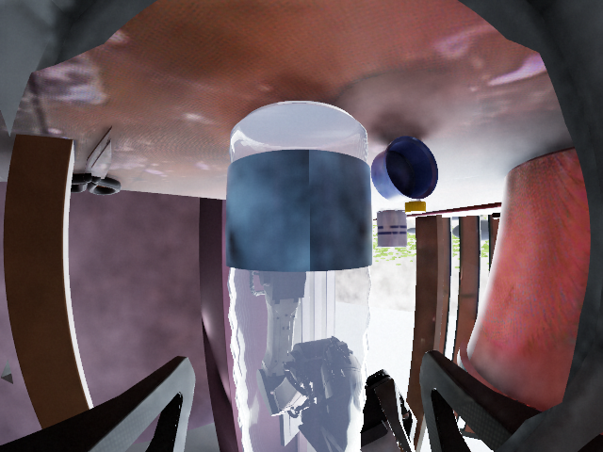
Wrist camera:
Between the water bottle at pixel x=271, y=223 and the blue striped white can at pixel x=393, y=218, which is at greater depth?
The blue striped white can
Could you estimate how far the scissors at pixel x=95, y=162 is from the camera?
13.2 cm
Estimate the camera's range to the long thin rod at pixel x=444, y=211.
42.2 cm
